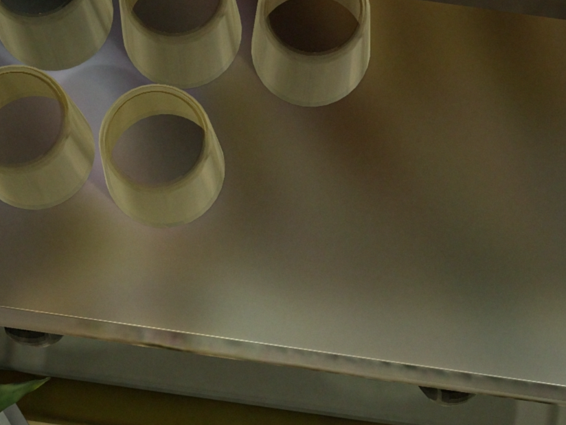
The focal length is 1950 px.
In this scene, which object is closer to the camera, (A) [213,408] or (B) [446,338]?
(B) [446,338]

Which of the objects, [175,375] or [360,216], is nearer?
[360,216]

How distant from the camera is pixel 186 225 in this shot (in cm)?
106.2

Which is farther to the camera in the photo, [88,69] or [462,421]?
[462,421]

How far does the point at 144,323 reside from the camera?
3.457 ft

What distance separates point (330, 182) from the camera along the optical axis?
1.067 metres

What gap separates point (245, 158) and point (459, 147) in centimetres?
11.8

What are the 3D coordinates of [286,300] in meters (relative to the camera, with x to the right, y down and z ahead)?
(0.002, 0.048, 1.056)

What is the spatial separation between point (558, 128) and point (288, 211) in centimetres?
15.6

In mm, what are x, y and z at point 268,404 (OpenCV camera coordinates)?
(-11, 141, 1433)

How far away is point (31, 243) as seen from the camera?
1.060 meters

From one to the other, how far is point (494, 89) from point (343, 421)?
0.460 m

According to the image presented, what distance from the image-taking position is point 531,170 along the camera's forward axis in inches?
42.06

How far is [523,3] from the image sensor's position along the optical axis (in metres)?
0.345

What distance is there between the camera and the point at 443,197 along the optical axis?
106.6 centimetres

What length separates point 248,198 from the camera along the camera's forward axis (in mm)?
1065

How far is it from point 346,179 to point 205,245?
3.35 inches
